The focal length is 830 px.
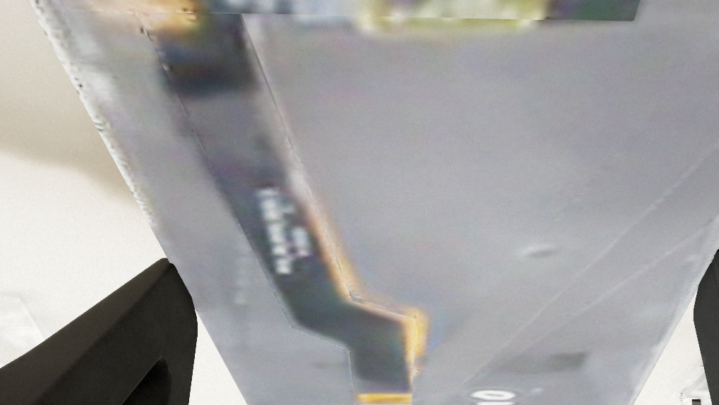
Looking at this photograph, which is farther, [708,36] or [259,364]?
[259,364]

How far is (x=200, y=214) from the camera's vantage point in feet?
0.342

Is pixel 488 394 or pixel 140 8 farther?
pixel 488 394

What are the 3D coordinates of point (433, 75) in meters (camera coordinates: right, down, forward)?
(0.007, -0.013, 0.082)

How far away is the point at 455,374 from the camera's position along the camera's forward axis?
0.478ft

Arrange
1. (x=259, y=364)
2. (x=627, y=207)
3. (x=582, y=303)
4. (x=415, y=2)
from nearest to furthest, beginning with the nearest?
(x=415, y=2) < (x=627, y=207) < (x=582, y=303) < (x=259, y=364)

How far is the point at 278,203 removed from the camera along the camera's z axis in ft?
0.327

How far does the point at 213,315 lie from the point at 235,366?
0.065ft

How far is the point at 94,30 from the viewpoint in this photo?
0.257 ft

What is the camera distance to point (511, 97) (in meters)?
0.085

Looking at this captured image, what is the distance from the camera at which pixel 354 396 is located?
152 mm

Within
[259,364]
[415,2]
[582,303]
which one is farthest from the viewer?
[259,364]

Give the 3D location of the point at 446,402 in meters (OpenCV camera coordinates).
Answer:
(0.016, 0.038, 0.157)

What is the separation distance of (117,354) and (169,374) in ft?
0.060

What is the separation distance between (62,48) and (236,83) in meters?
0.017

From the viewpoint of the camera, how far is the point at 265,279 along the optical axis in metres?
0.118

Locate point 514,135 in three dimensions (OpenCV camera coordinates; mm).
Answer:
(17, -7, 90)

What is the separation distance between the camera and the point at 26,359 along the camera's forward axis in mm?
86

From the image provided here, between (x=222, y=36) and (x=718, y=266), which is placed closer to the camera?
(x=222, y=36)

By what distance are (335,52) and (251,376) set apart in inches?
3.28

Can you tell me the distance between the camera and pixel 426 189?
99mm

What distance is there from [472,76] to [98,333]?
0.049 metres
